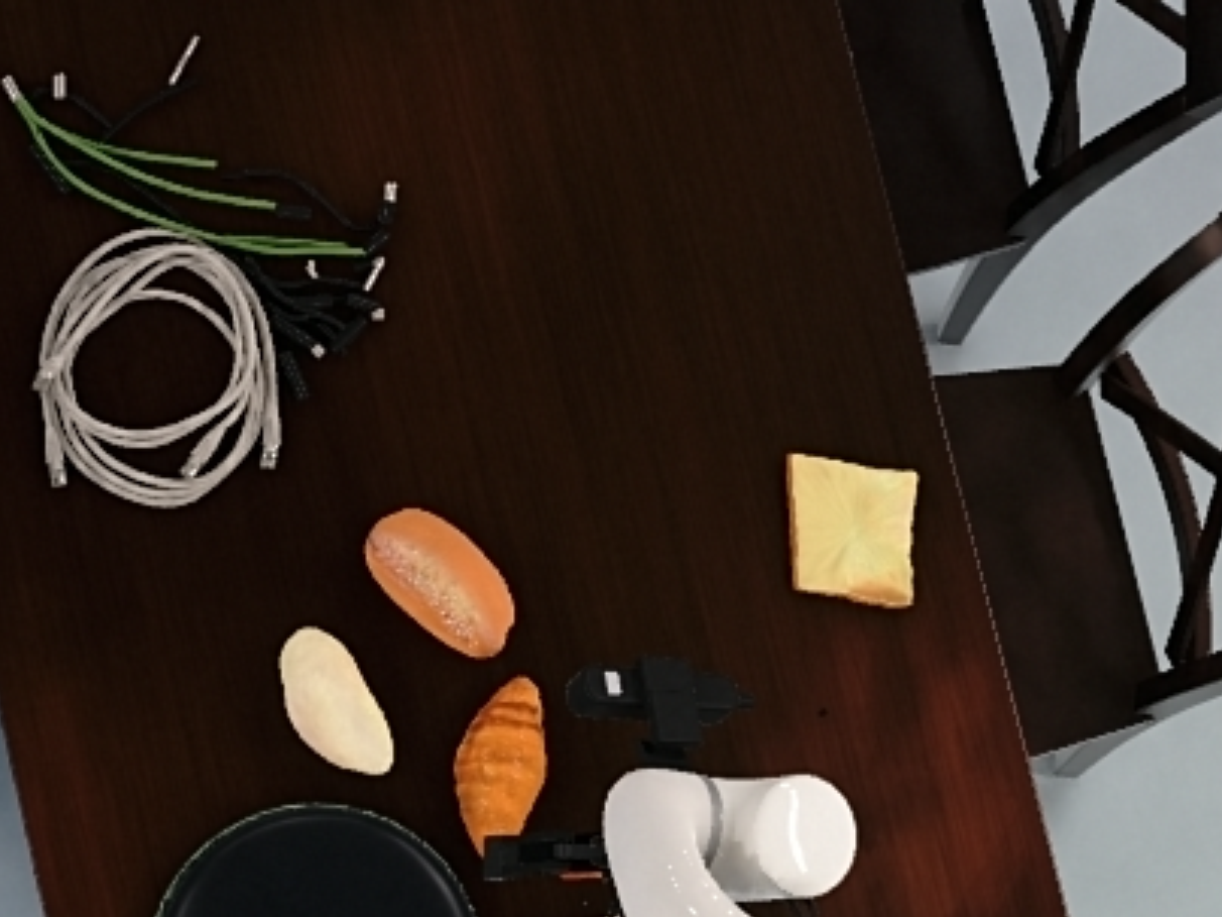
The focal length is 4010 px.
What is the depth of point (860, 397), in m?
3.330
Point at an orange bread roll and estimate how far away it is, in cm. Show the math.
Location: (458, 573)
Opposite edges: (381, 520), (504, 644)
Span in the image = √((504 − 381)² + (644 − 520)²) = 175 px
Real span ≈ 14.1 cm
Distance from the camera = focal length × real span ÷ span in the image = 4010 × 14.1 ÷ 175 = 323.1 cm
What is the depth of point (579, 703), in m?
2.905
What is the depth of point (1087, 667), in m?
3.692
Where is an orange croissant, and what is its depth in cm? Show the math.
Location: (500, 733)
Opposite edges: (453, 767), (543, 767)
Span in the image = 543 − 453 = 90 px
Real span ≈ 7.1 cm
Distance from the camera = focal length × real span ÷ span in the image = 4010 × 7.1 ÷ 90 = 316.3 cm
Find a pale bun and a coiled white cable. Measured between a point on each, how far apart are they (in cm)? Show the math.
Pale bun: pixel (307, 661), depth ≈ 313.9 cm
Coiled white cable: pixel (231, 276), depth ≈ 318.6 cm
Gap in the image plane ≈ 31.4 cm
Depth gap = 318.6 − 313.9 = 4.7 cm
Distance = √(gap in the image plane² + depth gap²) = √(31.4² + 4.7²) = 31.7 cm
